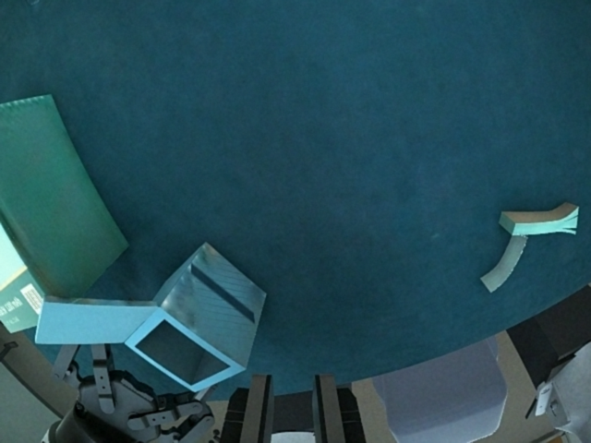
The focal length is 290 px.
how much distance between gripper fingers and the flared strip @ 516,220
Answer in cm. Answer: 20.0
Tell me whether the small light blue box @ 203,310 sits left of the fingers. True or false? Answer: True.
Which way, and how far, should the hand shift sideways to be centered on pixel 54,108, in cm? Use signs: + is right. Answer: -20.9
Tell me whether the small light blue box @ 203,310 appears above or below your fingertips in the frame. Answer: Above.
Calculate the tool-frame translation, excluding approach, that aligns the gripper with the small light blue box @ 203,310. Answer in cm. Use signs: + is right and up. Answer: [-6.0, -2.4]
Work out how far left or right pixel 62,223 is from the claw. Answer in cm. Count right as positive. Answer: -17.5
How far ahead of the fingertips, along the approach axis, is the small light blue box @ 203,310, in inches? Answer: 3.5
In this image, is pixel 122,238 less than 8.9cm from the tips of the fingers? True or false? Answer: False.
